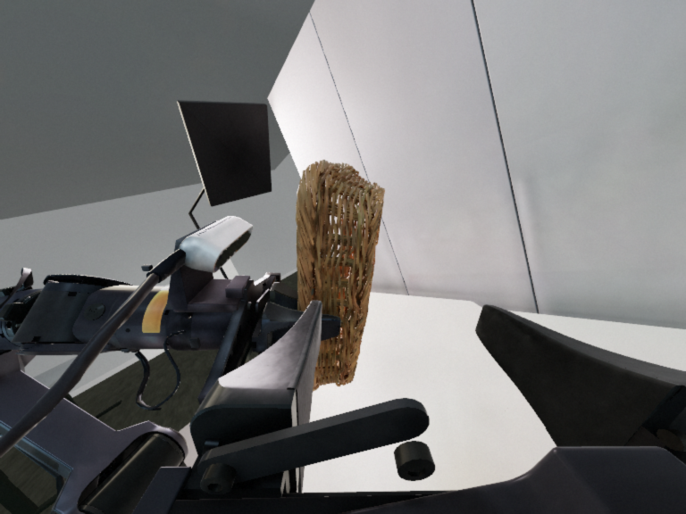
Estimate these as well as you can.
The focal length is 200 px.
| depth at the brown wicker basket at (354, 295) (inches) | 7.7 |
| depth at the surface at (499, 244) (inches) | 21.6 |
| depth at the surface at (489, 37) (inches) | 16.1 |
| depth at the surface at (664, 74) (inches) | 12.0 |
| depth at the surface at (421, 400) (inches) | 16.5 |
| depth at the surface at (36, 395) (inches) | 10.2 |
